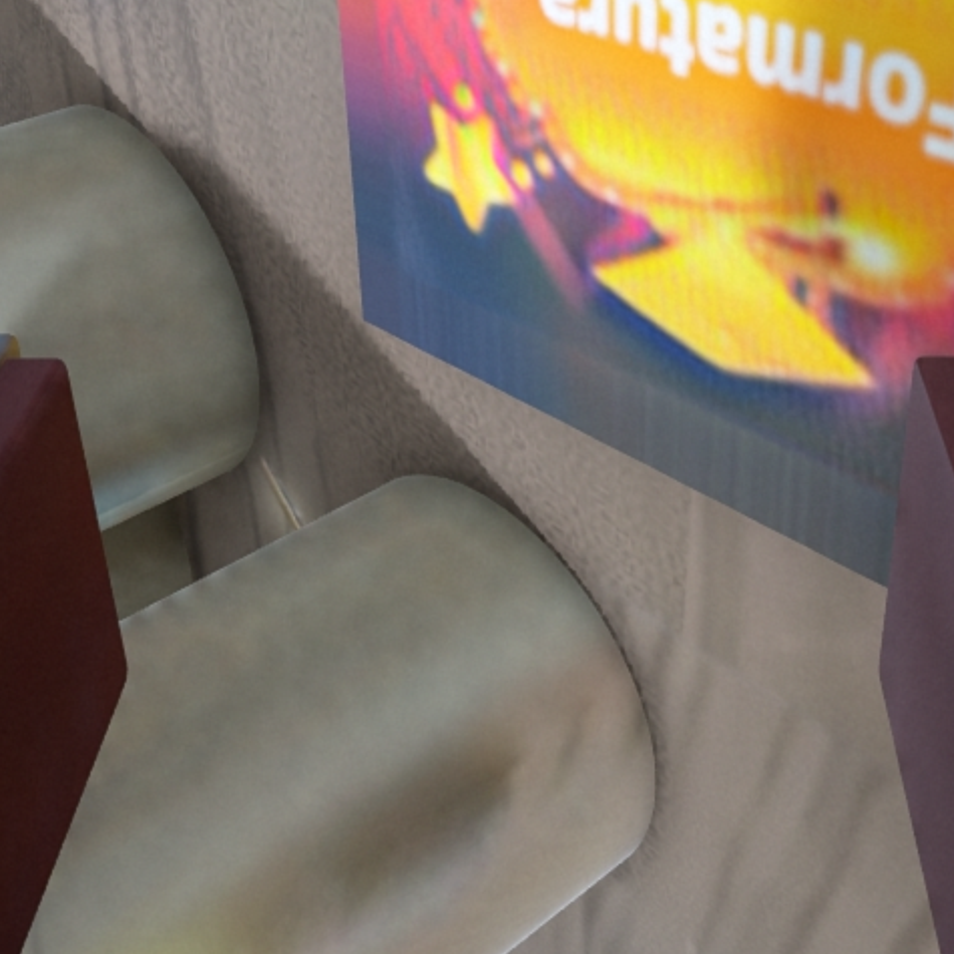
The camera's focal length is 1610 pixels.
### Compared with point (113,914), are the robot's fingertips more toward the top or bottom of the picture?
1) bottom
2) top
2)

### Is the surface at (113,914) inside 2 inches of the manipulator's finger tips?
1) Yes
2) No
2)

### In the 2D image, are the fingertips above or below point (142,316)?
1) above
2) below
2)

